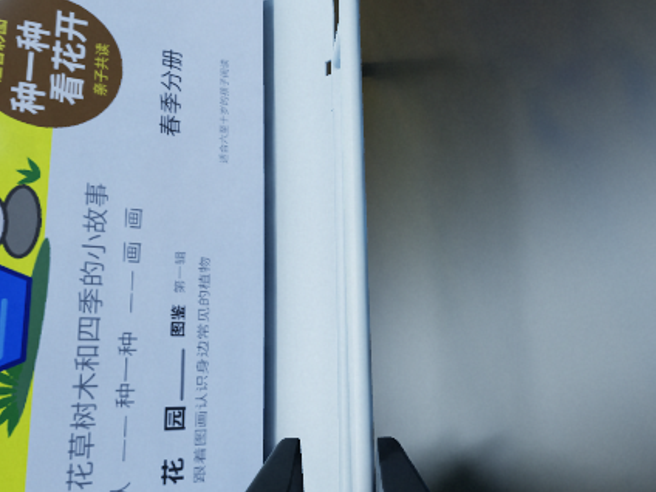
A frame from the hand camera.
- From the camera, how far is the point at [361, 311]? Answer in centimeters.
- Approximately 9.8 centimeters.
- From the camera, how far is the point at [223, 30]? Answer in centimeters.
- Approximately 16.6 centimeters.
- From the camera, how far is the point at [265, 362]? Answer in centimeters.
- Approximately 15.9 centimeters.
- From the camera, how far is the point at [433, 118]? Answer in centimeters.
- Approximately 14.7 centimeters.
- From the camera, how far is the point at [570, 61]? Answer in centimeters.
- Approximately 13.3 centimeters.
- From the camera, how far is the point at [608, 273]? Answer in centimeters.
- Approximately 12.3 centimeters.
